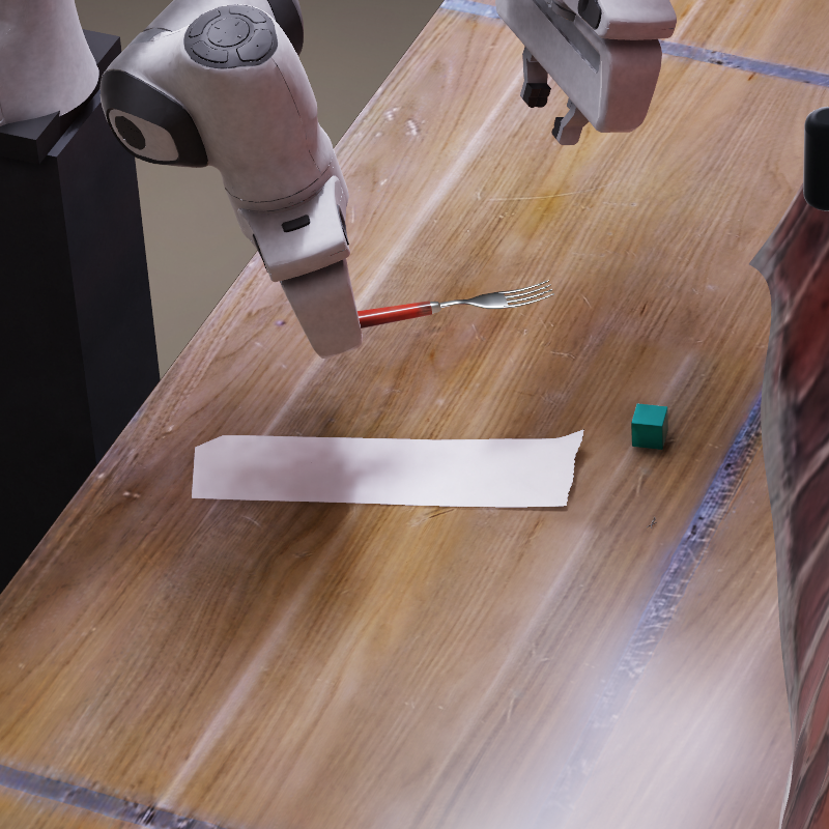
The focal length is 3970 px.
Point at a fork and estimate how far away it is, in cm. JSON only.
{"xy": [394, 315], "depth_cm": 312.8}
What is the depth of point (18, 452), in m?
3.809
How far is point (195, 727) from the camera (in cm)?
296.0
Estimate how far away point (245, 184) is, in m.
2.998
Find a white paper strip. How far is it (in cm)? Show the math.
Position in the image: (282, 476)
Edges: (193, 474), (573, 467)
Apparent span = sqrt((573 - 193)^2 + (474 - 467)^2) = 380 px
Physical span ≈ 30.3 cm
Depth = focal length * physical span / apparent span = 3970 * 30.3 / 380 = 316.6 cm
